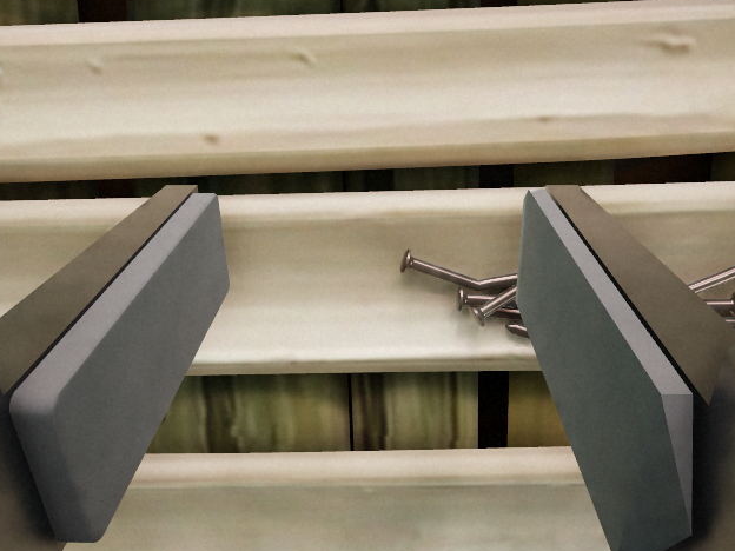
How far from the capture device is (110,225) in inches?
3.91

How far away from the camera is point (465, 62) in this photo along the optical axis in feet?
0.311

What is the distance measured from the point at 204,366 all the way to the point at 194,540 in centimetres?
3.5

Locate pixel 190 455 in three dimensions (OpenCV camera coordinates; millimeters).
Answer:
(-31, 31, 102)

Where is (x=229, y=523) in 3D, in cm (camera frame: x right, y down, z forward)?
(-2.6, 4.6, 10.8)

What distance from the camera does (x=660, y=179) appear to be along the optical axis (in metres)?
0.124

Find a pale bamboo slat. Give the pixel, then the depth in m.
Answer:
[180, 97], 0.098 m

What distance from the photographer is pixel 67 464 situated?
0.135ft

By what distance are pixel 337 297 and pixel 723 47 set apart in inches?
2.92

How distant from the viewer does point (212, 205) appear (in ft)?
0.242

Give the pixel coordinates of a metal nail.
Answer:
(487, 311)

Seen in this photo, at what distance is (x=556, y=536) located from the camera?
10.7 cm

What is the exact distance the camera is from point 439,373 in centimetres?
10.8

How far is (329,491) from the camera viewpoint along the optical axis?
0.102 metres

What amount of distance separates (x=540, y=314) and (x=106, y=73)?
7.9 centimetres

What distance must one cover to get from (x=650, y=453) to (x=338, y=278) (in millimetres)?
69
